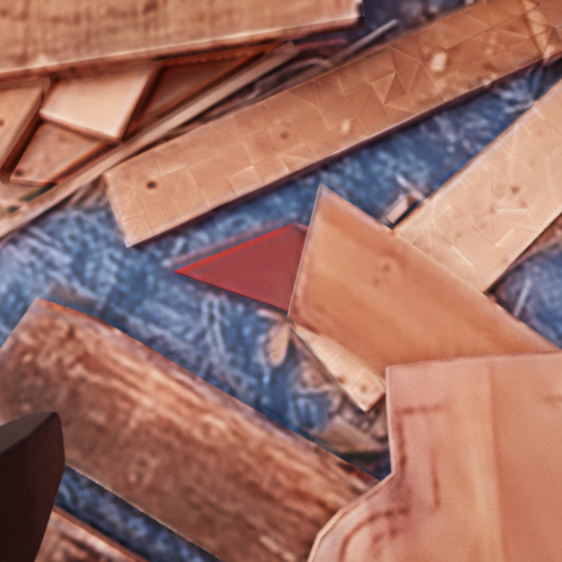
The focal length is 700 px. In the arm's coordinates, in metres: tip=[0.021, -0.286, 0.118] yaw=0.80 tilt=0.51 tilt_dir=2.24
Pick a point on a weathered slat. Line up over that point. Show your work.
Weathered slat: at (212, 489)
Going straight down, the gripper lands at: (272, 440)
Offset right in the picture ≈ -0.022 m
Offset up in the picture ≈ -0.017 m
Picture right, in the arm's axes = (cos(yaw), sin(yaw)) = (cos(0.80), sin(0.80)) = (0.697, 0.717)
Picture up, in the arm's axes = (-sin(yaw), cos(yaw)) = (-0.717, 0.697)
Move = offset right * picture right + offset up * picture up = -0.022 * (0.697, 0.717) + (-0.017) * (-0.717, 0.697) = (-0.003, -0.028) m
New position = tip + move = (0.021, -0.286) + (-0.003, -0.028) = (0.018, -0.314) m
Distance to move = sqrt((-0.003)^2 + (-0.028)^2) = 0.028 m
Lined up already (within 0.02 m)? 0.028 >= 0.02, so no
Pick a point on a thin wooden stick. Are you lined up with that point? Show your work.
Thin wooden stick: at (181, 117)
Going straight down, the gripper lands at: (272, 440)
Offset right in the picture ≈ -0.038 m
Offset up in the picture ≈ 0.130 m
Picture right, in the arm's axes = (cos(yaw), sin(yaw)) = (cos(0.80), sin(0.80)) = (0.697, 0.717)
Picture up, in the arm's axes = (-sin(yaw), cos(yaw)) = (-0.717, 0.697)
Move = offset right * picture right + offset up * picture up = -0.038 * (0.697, 0.717) + 0.130 * (-0.717, 0.697) = (-0.120, 0.063) m
New position = tip + move = (0.021, -0.286) + (-0.120, 0.063) = (-0.099, -0.223) m
Distance to move = sqrt((-0.120)^2 + 0.063^2) = 0.136 m
Lined up (within 0.02 m)? 0.136 >= 0.02, so no
